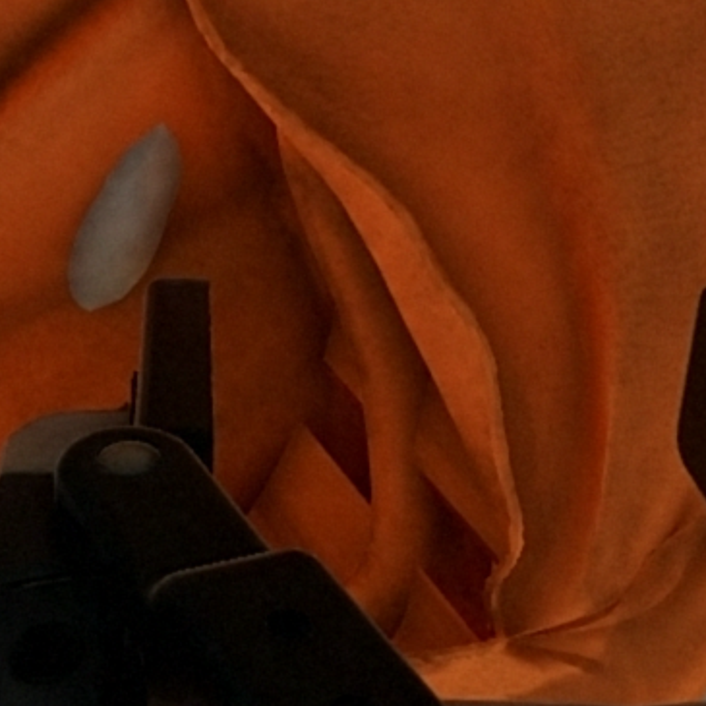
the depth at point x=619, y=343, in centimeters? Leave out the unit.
24.0
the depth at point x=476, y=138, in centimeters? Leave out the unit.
24.6
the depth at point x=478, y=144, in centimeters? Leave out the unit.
24.6
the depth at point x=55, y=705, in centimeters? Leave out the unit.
12.1
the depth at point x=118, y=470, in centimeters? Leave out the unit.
11.7
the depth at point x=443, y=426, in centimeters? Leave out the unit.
24.3
